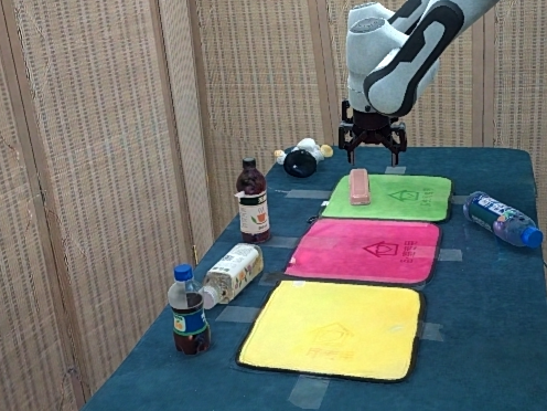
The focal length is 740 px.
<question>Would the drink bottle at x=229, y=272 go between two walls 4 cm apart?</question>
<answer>No</answer>
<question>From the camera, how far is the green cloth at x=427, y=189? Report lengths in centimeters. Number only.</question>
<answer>187</answer>
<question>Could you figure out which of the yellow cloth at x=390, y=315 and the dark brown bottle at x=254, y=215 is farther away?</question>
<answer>dark brown bottle</answer>
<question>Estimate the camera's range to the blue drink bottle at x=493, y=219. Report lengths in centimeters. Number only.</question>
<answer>157</answer>
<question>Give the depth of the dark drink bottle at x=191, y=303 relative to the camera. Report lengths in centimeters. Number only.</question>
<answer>123</answer>
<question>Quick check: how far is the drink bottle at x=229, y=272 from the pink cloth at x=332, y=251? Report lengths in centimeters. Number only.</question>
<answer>26</answer>
